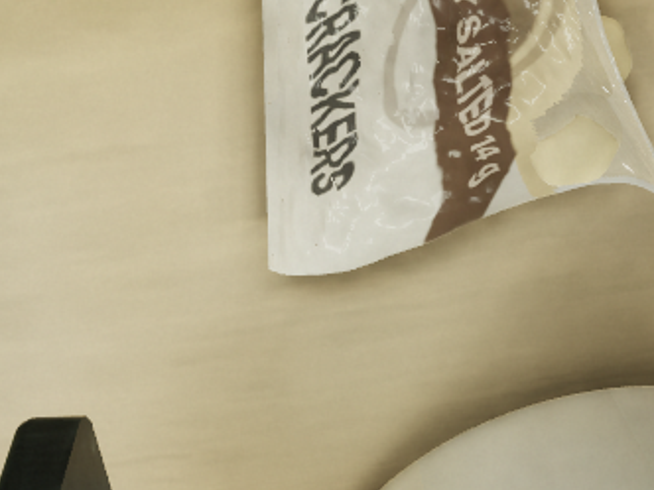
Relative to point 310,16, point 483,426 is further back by 56 millimetres.
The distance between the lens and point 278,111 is 225 millimetres.
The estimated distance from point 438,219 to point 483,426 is 62 millimetres.
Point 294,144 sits 226 millimetres from the camera.
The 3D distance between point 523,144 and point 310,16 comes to 48 millimetres.
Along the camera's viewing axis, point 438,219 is 232 millimetres out.
